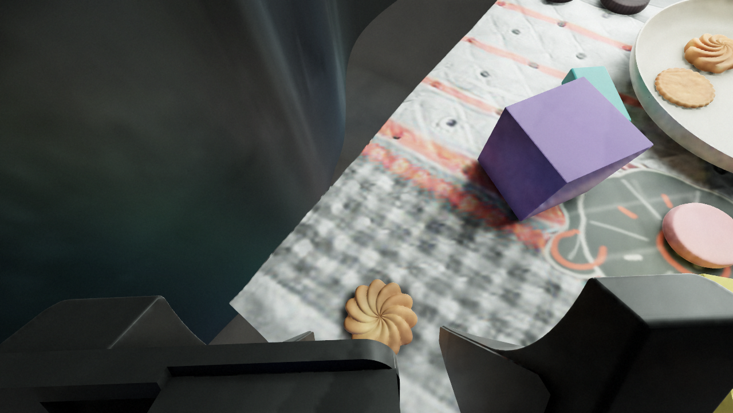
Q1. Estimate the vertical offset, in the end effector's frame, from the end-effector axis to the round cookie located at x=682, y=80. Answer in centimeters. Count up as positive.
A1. 11.4

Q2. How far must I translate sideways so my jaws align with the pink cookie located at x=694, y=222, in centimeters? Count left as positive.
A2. -21.9

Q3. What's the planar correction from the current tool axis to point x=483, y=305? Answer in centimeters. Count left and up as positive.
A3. [-7.3, -1.7]

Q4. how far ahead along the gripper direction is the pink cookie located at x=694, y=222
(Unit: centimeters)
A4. 6.5

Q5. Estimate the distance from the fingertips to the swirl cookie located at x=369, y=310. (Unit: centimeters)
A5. 3.7

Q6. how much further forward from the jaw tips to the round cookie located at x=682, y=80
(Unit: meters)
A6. 0.164

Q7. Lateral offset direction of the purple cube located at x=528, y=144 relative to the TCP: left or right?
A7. right

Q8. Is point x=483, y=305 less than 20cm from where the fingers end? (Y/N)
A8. Y.

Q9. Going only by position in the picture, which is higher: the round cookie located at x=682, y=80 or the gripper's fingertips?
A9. The round cookie located at x=682, y=80.

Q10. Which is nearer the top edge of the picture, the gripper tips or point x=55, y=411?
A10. The gripper tips.

